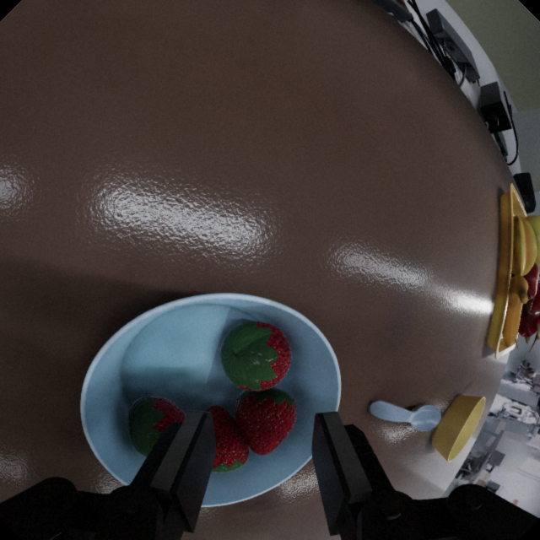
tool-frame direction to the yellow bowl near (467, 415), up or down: down
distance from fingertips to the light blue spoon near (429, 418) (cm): 29.4
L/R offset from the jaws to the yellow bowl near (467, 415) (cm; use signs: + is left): -28.3
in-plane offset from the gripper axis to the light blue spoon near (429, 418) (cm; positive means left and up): (-20.3, -14.3)
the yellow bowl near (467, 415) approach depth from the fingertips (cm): 15.8
